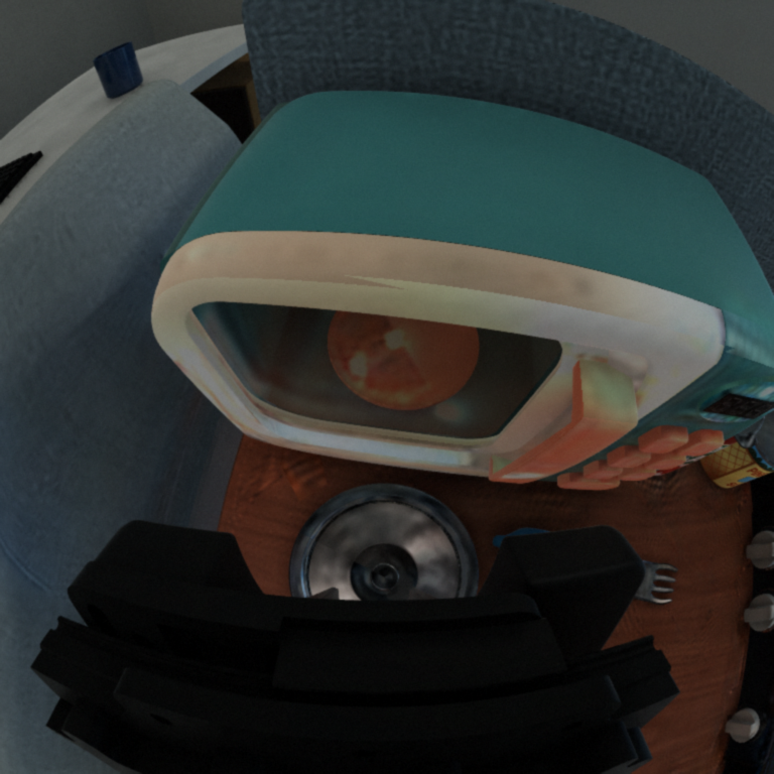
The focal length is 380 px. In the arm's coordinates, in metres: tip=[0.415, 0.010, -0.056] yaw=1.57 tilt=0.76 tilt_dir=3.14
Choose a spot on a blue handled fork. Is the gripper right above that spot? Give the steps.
Blue handled fork: at (645, 592)
Where the gripper would land: (374, 588)
Error right in the image ≈ 0.165 m
Error up in the image ≈ -0.024 m
Image right, in the arm's axes = (cos(yaw), sin(yaw)) = (cos(1.57), sin(1.57)) = (0.001, 1.000)
Image up, in the arm's axes = (-sin(yaw), cos(yaw)) = (-1.000, 0.001)
Move = error right * image right + error up * image up = 0.165 * (0.001, 1.000) + (-0.024) * (-1.000, 0.001) = (0.024, 0.165) m
Goal = tip + move = (0.415, 0.010) + (0.024, 0.165) = (0.439, 0.175) m
Length of the move = sqrt(0.024^2 + 0.165^2) = 0.167 m
Lined up (within 0.02 m)? 0.167 >= 0.02, so no
